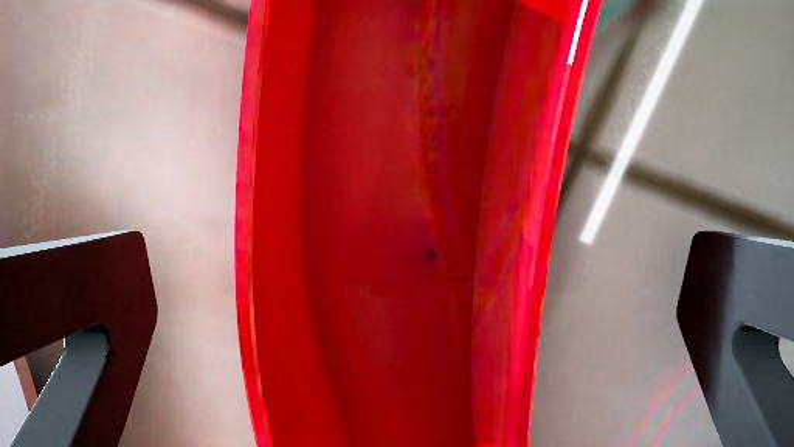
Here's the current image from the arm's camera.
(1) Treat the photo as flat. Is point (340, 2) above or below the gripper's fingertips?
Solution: above
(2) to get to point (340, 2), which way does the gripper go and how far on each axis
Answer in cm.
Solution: left: 1.2, up: 3.3, forward: 3.0
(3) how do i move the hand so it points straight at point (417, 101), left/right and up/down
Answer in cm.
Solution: right: 0.1, up: 1.8
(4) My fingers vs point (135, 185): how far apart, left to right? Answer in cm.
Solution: left: 4.9
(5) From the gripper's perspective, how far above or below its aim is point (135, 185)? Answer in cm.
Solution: up: 0.3
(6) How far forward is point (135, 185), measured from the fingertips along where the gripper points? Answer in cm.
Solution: 2.6
